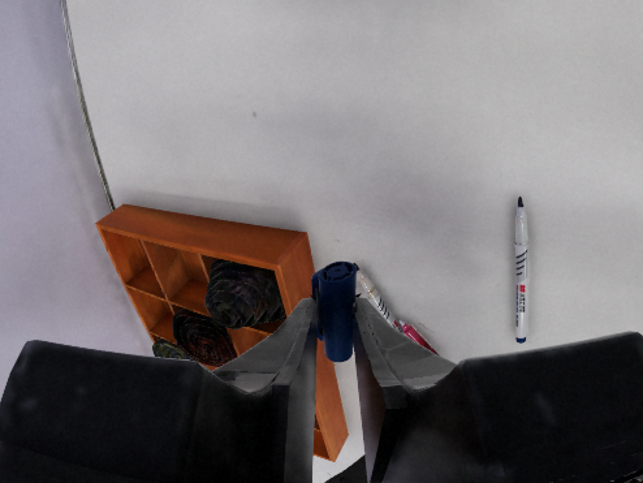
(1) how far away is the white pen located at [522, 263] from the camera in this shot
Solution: ~10.5 inches
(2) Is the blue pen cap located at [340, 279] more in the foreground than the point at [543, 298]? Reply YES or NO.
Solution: YES
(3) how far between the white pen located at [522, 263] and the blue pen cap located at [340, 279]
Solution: ~7.7 inches
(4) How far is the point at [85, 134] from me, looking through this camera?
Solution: ~17.7 inches
